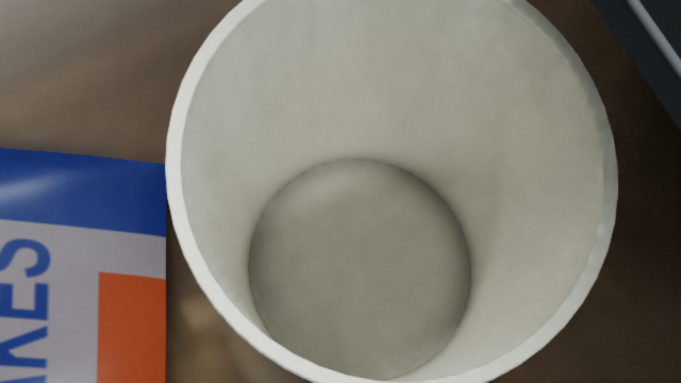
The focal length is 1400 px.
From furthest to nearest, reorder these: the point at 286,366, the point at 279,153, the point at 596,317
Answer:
the point at 596,317 > the point at 279,153 > the point at 286,366

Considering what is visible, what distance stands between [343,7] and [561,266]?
0.230ft

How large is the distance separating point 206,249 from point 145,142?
0.103 m

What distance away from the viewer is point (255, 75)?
0.300 meters

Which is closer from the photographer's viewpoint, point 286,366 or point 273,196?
point 286,366

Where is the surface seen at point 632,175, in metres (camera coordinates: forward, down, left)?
(0.382, -0.004, -0.079)

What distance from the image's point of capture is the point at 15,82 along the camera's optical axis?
0.380m

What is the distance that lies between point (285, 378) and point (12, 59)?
0.375 feet

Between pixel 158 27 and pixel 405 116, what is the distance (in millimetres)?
83

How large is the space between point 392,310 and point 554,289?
0.090 meters

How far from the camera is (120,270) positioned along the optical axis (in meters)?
0.358

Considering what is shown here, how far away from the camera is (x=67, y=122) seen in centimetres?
37.8

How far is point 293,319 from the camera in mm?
361

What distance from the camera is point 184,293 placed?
368mm

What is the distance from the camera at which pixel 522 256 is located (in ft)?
1.047

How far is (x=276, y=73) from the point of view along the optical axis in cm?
30.8

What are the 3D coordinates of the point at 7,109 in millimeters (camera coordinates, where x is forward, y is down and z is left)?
(378, -22, 90)

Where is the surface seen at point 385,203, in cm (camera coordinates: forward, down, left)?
(37.0, 0.3, -1.2)

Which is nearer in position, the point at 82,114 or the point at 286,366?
the point at 286,366

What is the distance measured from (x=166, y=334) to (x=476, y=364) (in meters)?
0.118

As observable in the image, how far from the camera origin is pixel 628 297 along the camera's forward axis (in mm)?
373

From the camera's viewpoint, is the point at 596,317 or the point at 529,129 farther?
the point at 596,317

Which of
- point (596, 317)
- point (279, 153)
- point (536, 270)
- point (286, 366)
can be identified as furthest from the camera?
point (596, 317)
